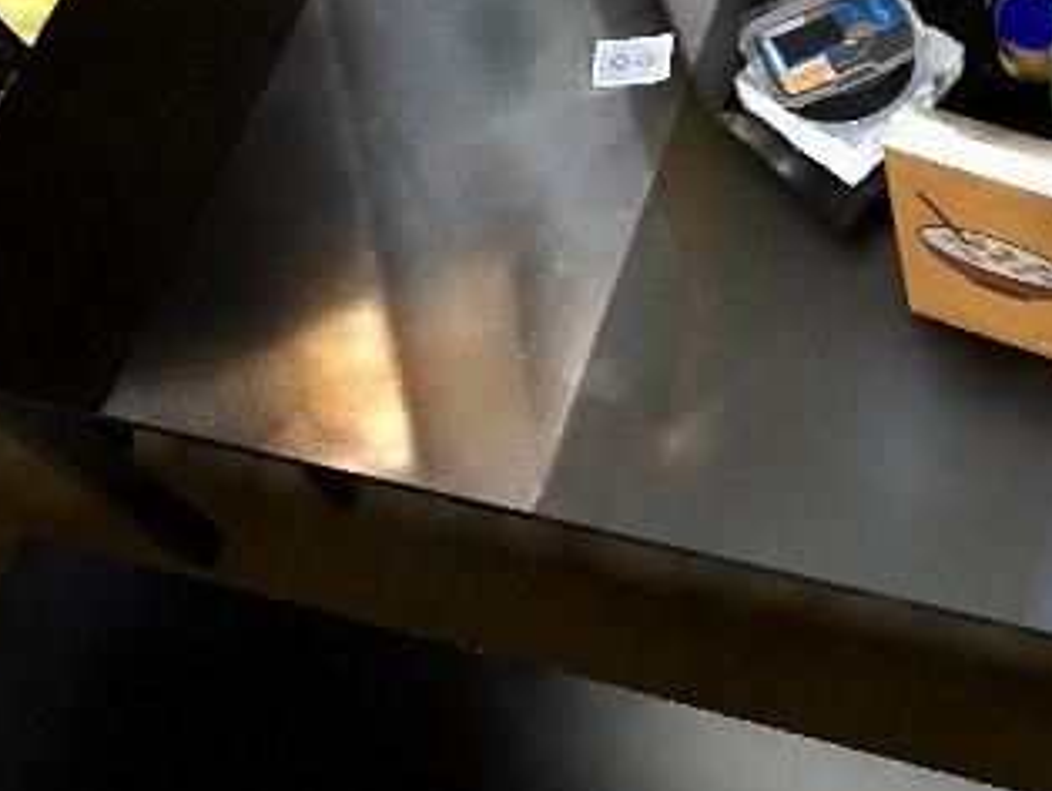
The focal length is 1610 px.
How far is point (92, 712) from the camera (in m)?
1.915
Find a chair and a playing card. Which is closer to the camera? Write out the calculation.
Chair: pixel (5, 58), depth ≈ 231.1 cm
Playing card: pixel (624, 68), depth ≈ 181.9 cm
Comparison: 181.9 < 231.1
Closer: playing card
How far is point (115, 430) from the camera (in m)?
2.579
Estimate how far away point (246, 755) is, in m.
1.842
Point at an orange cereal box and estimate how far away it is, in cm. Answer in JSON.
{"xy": [1003, 242], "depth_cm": 138.6}
